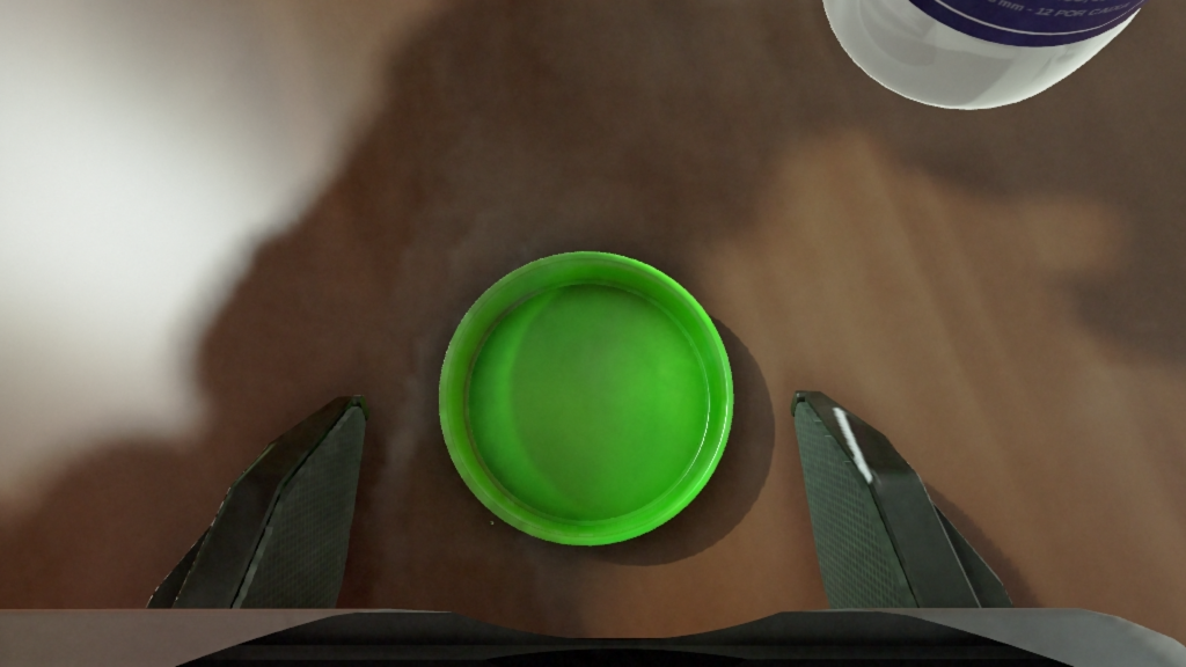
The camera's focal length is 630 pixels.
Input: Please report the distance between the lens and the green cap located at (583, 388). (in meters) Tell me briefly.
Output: Looks like 0.13 metres.
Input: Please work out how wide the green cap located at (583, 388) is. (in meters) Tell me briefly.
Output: Looks like 0.06 metres.
